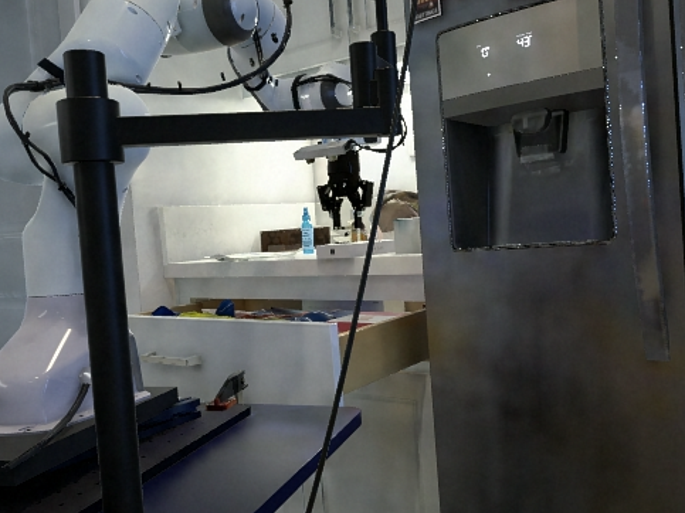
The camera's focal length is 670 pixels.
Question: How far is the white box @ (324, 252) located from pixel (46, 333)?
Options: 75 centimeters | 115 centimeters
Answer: 75 centimeters

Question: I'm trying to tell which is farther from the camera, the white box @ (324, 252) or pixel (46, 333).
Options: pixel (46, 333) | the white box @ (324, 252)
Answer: the white box @ (324, 252)

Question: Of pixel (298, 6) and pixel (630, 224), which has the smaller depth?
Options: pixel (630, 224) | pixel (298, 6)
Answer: pixel (630, 224)

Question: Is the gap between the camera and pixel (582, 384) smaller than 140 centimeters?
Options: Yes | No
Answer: Yes

